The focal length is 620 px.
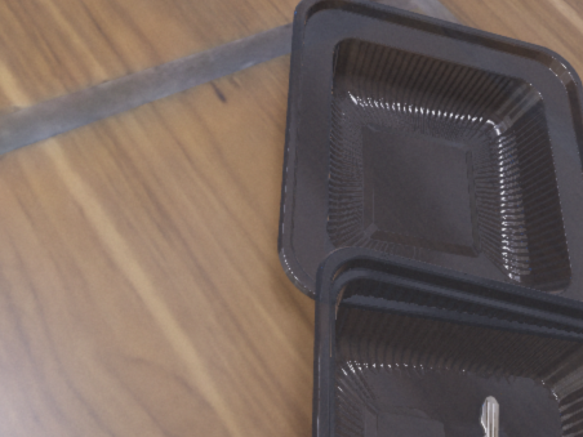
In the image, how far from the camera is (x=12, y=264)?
8.95 inches

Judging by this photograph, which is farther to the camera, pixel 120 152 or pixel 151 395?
pixel 120 152

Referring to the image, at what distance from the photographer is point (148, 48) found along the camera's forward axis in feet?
0.99

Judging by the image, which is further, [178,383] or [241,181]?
[241,181]

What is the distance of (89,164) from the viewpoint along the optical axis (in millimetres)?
259

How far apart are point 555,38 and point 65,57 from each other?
29.8 centimetres

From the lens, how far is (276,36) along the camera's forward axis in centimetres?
33.0

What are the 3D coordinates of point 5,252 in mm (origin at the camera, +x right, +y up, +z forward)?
(-105, -12, 229)

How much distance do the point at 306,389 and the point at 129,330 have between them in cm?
6.9

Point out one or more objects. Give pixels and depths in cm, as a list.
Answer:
- key [493,417]: 24.2 cm

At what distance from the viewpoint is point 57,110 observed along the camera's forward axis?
0.27m

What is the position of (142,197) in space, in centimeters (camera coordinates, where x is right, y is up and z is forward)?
(-6.1, 0.8, 25.7)

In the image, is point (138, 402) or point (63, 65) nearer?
point (138, 402)

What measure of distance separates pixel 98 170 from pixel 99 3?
10.1cm

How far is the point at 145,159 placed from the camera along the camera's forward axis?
26.7 cm

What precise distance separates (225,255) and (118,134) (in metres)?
0.07

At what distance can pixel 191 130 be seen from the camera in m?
0.28

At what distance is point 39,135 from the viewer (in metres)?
0.26
